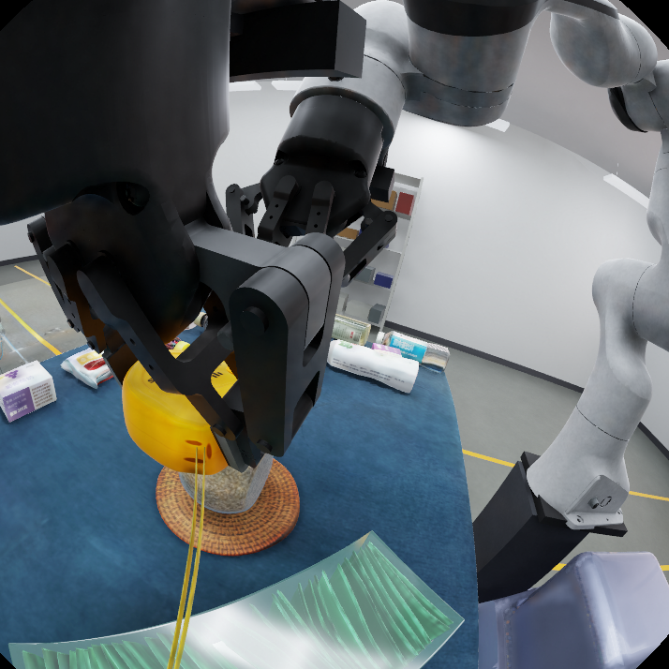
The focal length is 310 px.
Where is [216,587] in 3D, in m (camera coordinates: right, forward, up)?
(-0.096, 0.184, -0.209)

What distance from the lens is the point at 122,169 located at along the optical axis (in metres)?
0.040

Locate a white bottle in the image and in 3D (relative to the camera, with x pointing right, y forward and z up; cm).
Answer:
(364,362), at (5.9, 61.7, -5.5)

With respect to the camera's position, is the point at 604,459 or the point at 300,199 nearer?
the point at 300,199

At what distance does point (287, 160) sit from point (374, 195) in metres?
0.101

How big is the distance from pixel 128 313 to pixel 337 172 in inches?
7.04

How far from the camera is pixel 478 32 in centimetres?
11.6

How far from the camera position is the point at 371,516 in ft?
0.999

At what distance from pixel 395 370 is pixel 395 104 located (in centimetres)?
48.7

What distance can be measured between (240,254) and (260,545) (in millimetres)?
279

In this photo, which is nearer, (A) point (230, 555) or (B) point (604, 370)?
(A) point (230, 555)

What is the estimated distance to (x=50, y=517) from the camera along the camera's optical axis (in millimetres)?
166

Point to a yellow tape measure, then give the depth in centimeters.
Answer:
(157, 429), 10.0 centimeters

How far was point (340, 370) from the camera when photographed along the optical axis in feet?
2.132

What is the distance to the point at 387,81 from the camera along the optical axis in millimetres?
177

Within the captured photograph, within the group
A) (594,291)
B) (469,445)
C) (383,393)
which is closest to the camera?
(594,291)

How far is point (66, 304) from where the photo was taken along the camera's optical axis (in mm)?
84

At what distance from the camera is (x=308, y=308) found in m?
0.055

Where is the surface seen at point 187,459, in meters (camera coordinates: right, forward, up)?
(-0.056, 0.103, -0.048)
